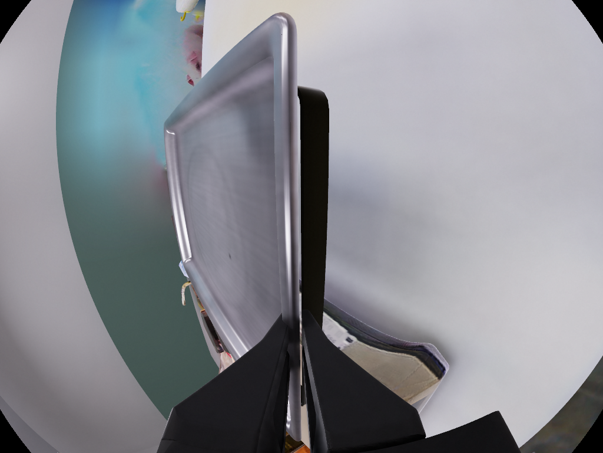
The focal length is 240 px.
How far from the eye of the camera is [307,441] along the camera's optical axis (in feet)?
1.069

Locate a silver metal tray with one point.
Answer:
[257,124]

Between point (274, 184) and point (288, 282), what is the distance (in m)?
0.047

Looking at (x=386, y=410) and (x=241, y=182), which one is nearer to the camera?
(x=386, y=410)

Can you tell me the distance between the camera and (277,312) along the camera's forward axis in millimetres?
135

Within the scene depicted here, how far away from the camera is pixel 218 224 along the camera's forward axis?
0.195 metres

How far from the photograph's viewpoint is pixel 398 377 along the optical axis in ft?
0.567

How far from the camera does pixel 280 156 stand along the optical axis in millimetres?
66

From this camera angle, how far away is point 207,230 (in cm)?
23.4

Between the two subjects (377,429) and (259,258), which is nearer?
(377,429)

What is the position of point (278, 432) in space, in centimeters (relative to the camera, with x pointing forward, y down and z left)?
(6.7, 7.6, 0.8)

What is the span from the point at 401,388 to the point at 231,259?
0.599 ft

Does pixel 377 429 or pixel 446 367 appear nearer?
pixel 377 429

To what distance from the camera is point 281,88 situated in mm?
58

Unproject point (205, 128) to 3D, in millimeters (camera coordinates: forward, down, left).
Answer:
(178, -80, 78)

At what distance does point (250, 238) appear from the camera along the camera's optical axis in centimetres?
14.2

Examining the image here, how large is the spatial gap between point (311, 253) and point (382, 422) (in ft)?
0.244

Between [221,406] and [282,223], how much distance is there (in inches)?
2.04
